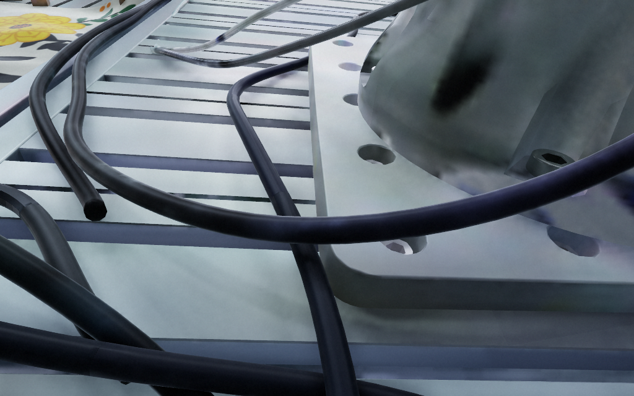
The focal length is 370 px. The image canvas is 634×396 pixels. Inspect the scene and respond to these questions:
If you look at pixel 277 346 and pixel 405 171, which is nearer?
pixel 277 346

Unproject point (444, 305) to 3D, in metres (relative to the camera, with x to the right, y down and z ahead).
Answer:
(0.035, 0.030, 0.102)

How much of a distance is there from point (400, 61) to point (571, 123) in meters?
0.060

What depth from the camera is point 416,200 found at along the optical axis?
11.9cm

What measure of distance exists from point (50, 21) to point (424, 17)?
0.552 meters

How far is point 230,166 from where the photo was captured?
0.504 feet

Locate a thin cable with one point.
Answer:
(339, 382)

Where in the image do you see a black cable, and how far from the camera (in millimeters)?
[281,380], 69 millimeters

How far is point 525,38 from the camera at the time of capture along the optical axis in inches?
4.24

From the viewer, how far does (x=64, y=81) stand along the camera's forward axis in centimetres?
19.7

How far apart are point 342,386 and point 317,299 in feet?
0.059

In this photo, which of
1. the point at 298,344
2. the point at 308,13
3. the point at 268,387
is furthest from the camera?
the point at 308,13

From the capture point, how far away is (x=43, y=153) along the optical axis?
147mm

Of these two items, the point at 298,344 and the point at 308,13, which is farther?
the point at 308,13

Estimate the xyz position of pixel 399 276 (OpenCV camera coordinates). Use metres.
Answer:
(0.021, 0.020, 0.093)

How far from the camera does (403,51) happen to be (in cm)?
13.9

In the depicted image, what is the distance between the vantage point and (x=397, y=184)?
125 millimetres

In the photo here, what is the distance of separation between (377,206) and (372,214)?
0.036 metres

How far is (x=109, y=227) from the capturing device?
120mm
